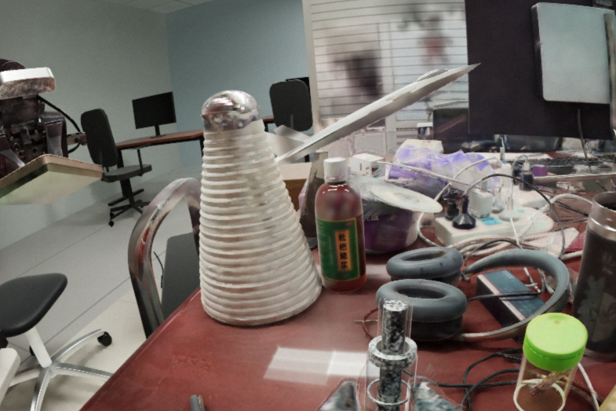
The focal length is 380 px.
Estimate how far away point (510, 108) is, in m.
0.806
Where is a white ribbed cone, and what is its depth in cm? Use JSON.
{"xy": [246, 266], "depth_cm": 41.1}
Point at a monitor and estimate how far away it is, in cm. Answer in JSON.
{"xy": [581, 28], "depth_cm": 67.2}
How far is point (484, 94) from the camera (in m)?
0.809
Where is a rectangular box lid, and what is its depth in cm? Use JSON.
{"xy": [48, 186], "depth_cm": 29.7}
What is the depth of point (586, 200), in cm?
62.6
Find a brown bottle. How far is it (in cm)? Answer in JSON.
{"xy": [337, 231], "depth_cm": 45.7}
